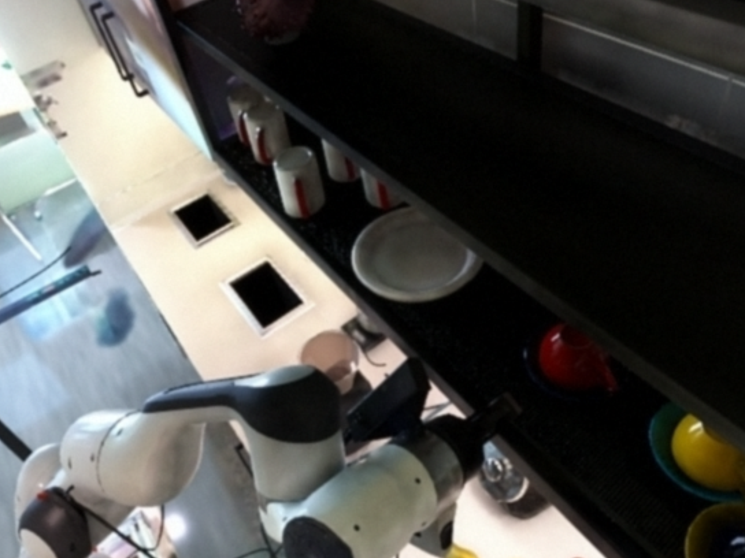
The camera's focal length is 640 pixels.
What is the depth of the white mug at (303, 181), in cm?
120.4
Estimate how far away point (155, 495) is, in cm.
73.6
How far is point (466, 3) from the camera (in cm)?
98.9
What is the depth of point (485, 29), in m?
0.983
